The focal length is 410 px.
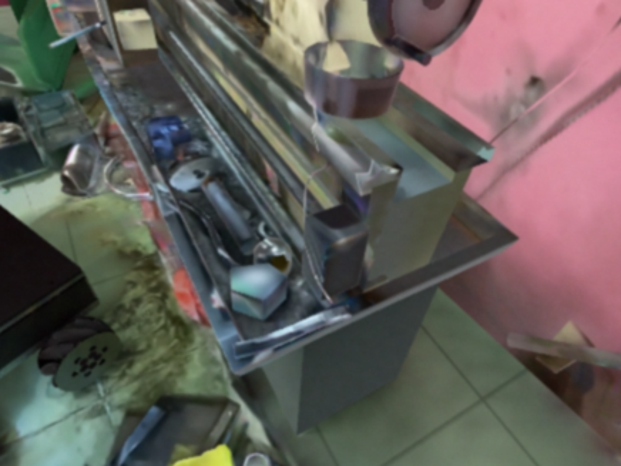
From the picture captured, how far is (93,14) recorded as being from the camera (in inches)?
39.91

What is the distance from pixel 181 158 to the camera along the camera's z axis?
746 millimetres

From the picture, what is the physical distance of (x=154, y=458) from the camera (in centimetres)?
83.4

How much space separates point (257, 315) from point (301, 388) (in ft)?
1.001

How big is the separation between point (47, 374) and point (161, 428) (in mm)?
273

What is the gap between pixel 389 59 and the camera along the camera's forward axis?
0.437 m

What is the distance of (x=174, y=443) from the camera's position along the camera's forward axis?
85.7 cm

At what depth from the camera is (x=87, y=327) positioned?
0.947 metres

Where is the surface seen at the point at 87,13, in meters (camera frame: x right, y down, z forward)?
(-0.545, -0.538, 1.027)

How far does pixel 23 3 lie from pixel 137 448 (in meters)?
2.142

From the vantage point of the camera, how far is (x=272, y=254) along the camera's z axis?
0.545 meters

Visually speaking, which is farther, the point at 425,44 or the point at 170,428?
the point at 170,428

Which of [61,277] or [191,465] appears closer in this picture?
[191,465]

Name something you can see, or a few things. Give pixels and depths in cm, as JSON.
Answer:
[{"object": "short hollow cylinder", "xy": [362, 90], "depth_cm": 38.8}, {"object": "spanner", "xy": [305, 327], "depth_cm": 47.9}, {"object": "dark scrap", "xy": [183, 422], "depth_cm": 89.0}]

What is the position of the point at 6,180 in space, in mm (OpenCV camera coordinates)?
(-1066, -185, 1476)

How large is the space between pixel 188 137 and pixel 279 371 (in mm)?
508

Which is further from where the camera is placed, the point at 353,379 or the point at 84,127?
the point at 84,127

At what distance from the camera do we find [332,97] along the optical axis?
1.307 ft
